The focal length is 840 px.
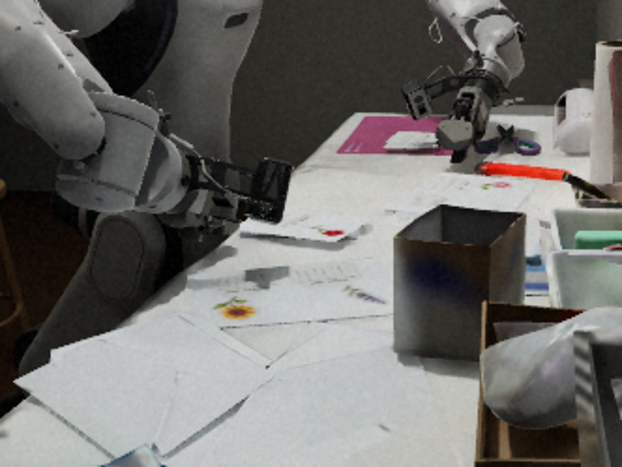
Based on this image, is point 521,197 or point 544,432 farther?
point 521,197

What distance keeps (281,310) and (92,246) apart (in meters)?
0.776

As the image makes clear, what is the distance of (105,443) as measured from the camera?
616mm

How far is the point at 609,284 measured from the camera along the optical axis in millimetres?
780

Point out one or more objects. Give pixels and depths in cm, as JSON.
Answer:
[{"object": "blank white sheet", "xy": [102, 391], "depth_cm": 68.5}]

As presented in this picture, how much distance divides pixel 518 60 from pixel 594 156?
1.238ft

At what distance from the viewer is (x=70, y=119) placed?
772mm

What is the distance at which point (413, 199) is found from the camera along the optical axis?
1198 millimetres

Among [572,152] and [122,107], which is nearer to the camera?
[122,107]

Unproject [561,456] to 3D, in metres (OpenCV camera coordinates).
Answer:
(0.169, 0.150, 0.567)

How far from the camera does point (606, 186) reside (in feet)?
3.377

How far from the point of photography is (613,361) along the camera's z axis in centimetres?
38.1

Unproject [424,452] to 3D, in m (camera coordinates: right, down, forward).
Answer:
(0.078, 0.149, 0.582)

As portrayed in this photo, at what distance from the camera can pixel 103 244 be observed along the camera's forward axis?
1515 mm

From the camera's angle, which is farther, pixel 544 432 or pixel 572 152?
pixel 572 152

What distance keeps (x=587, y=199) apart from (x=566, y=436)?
409 mm

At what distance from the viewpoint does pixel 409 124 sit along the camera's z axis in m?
1.671

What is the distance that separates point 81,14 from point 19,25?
1.182ft
